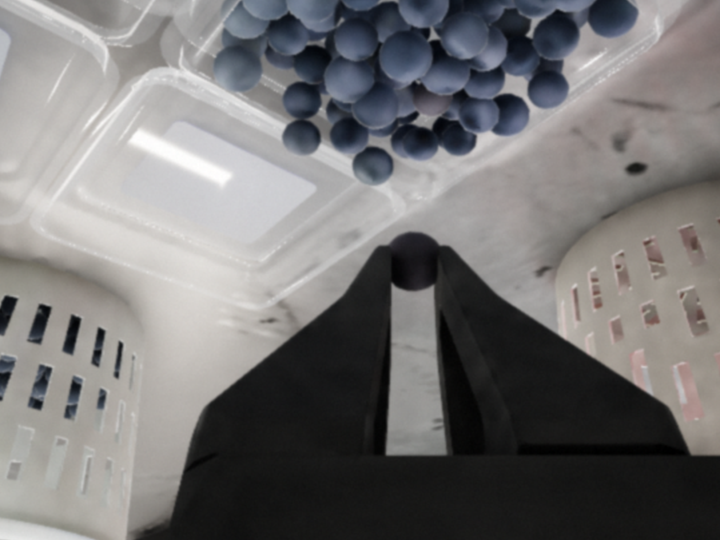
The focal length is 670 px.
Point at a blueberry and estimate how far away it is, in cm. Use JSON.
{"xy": [552, 38], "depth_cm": 19.4}
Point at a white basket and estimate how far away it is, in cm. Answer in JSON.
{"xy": [35, 504], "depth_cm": 27.0}
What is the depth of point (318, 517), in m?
0.067
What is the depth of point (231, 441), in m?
0.072
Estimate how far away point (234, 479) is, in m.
0.069
